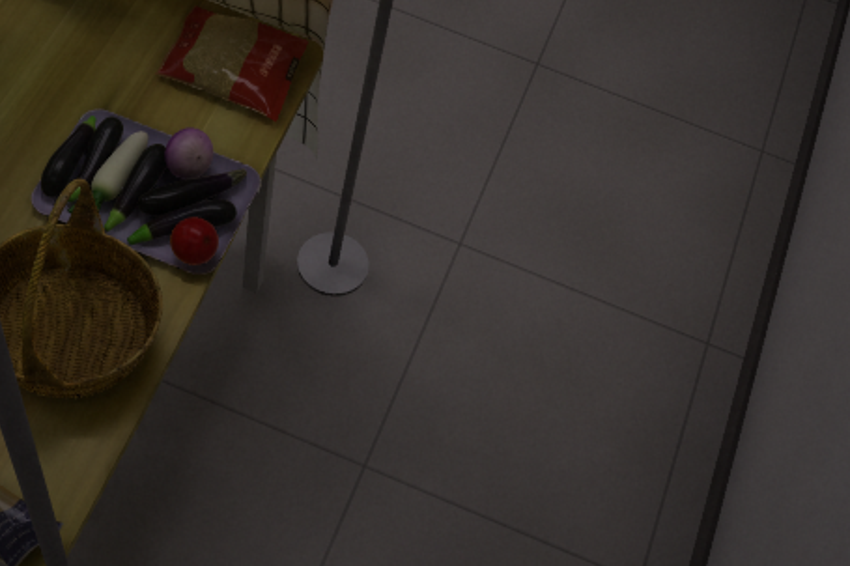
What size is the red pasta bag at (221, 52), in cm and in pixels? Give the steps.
Physical size ≈ 19.9 cm
Endpoints: (179, 36), (291, 80)
Size in the image = √((291 − 179)² + (80 − 36)²) = 120 px
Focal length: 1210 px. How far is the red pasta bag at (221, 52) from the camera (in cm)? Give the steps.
Distance = focal length × physical size / size in the image = 1210 × 19.9 / 120 = 200.7 cm
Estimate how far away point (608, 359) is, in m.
2.665
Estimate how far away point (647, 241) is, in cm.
283.1
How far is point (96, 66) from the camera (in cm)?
195.1
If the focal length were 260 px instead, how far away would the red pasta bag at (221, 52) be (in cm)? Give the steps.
Distance = focal length × physical size / size in the image = 260 × 19.9 / 120 = 43.1 cm
